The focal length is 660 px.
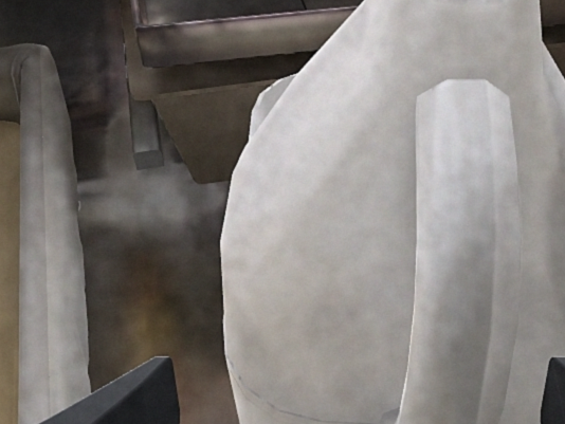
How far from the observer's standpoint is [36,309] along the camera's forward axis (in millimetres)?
263

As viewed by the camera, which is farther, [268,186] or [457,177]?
[268,186]

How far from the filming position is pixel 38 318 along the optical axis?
0.260 meters

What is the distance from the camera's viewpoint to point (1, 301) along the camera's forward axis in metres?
0.305

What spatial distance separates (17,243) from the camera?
33.0 centimetres

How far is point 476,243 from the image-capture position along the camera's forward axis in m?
0.117

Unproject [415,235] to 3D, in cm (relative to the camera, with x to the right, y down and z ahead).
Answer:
(2.9, 0.5, 14.3)

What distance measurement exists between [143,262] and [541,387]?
30.0 centimetres

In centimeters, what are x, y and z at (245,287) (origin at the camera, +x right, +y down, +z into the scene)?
(-0.9, 1.9, 16.9)

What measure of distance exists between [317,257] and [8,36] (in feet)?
1.790

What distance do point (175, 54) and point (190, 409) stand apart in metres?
0.189

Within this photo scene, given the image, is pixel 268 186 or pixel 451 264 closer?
pixel 451 264

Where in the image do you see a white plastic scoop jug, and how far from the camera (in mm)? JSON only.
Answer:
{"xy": [369, 410], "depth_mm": 175}

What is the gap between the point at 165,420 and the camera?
110 millimetres

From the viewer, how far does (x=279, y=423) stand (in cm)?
18.9

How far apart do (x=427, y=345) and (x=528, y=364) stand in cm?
4.9

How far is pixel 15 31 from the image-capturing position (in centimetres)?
62.1

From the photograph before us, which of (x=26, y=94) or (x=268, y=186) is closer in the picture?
(x=268, y=186)
